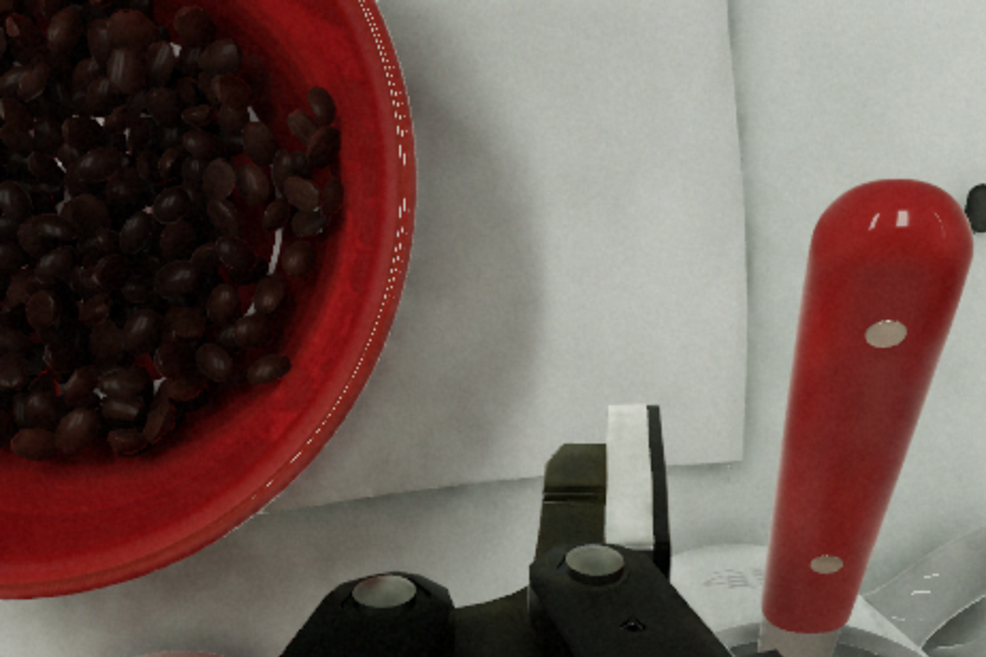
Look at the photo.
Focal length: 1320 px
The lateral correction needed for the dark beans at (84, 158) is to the left.
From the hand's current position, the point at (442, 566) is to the left.
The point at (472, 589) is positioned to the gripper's left.
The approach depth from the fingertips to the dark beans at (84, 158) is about 5.2 in.
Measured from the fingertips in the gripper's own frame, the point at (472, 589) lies 2.5 in left, 3.6 in down and 4.8 in forward.
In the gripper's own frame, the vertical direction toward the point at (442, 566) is down.
